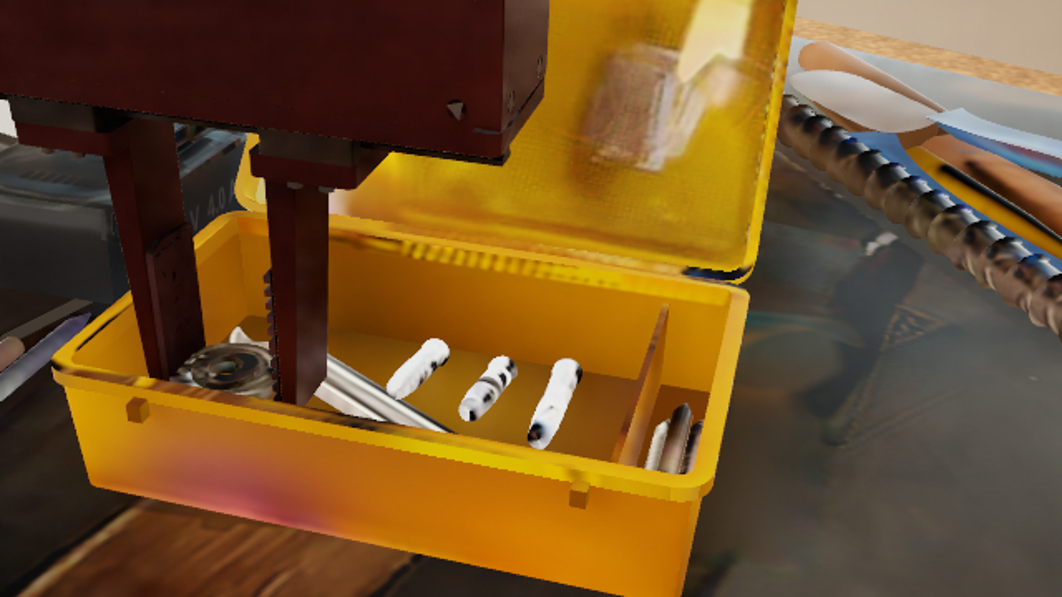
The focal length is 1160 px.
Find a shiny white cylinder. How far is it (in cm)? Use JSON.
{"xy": [568, 372], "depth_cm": 36.4}
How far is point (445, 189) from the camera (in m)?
0.39
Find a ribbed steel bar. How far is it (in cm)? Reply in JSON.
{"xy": [870, 173], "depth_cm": 50.0}
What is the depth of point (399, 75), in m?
0.25
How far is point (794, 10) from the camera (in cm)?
37.7
